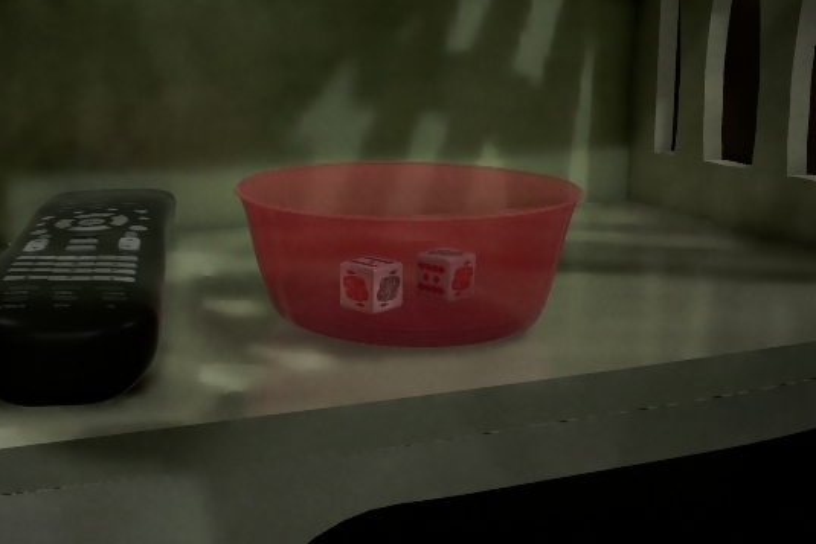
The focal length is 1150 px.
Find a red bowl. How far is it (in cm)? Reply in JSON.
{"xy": [496, 258], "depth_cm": 34.9}
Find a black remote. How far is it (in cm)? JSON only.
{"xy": [80, 331], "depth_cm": 30.7}
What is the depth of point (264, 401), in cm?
31.9
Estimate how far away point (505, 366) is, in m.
0.352
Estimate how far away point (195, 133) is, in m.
0.543
